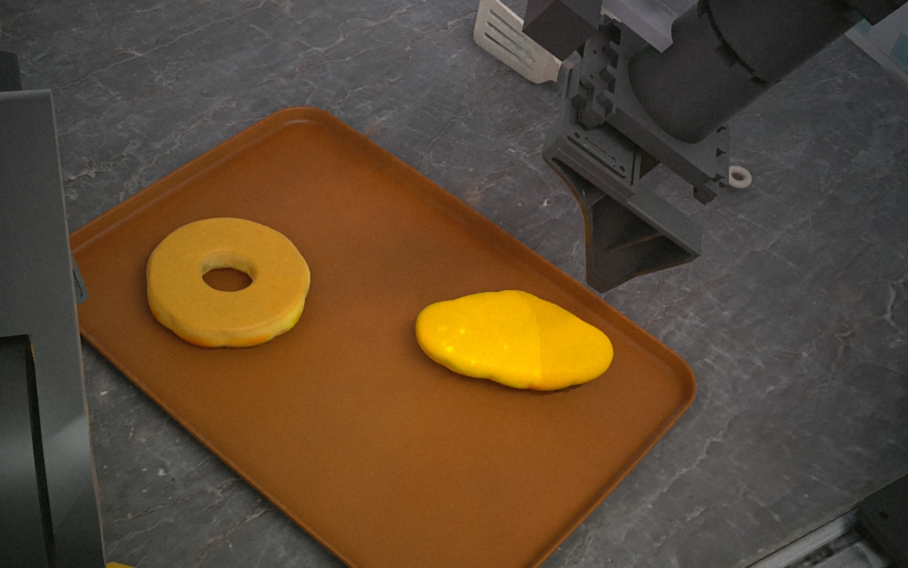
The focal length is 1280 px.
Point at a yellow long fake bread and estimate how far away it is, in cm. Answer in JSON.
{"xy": [507, 331], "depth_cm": 80.7}
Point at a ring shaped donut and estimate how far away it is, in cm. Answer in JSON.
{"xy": [178, 292], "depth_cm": 81.1}
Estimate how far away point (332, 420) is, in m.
0.789
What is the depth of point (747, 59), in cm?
60.5
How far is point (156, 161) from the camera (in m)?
0.926
